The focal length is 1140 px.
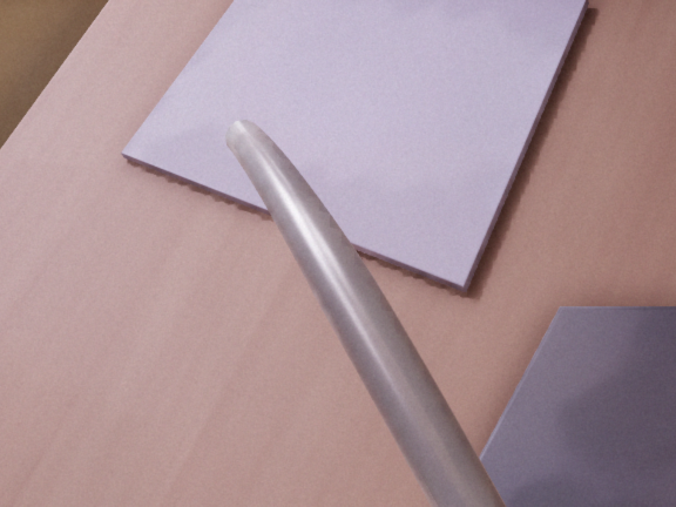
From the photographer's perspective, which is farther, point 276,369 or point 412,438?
point 276,369

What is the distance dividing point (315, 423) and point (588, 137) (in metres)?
0.10

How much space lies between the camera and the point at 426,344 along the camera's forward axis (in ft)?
0.92

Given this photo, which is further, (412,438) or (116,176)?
(116,176)

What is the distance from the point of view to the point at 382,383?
0.16m

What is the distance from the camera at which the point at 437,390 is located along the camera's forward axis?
0.15m

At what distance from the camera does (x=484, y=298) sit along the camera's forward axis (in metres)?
0.28

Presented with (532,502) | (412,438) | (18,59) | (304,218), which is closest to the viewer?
(412,438)

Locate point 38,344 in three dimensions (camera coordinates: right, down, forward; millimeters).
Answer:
(-86, 26, 325)

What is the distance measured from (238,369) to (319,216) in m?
0.13

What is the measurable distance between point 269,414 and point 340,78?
0.378 feet

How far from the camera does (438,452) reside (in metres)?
0.15

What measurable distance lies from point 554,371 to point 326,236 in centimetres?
9.9

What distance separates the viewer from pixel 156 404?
297 mm

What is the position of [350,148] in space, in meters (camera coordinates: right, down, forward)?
(0.004, -0.030, 0.328)

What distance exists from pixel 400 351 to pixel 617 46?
193 mm

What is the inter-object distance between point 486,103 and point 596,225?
54 mm

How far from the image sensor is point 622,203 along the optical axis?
0.946ft

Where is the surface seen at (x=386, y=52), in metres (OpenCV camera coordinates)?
(0.015, -0.061, 0.349)

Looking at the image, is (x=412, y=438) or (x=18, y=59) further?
(x=18, y=59)

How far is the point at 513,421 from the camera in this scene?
0.25 metres

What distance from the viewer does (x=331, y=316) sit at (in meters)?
0.17

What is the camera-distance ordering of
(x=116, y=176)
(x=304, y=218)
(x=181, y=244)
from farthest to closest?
(x=116, y=176) > (x=181, y=244) > (x=304, y=218)
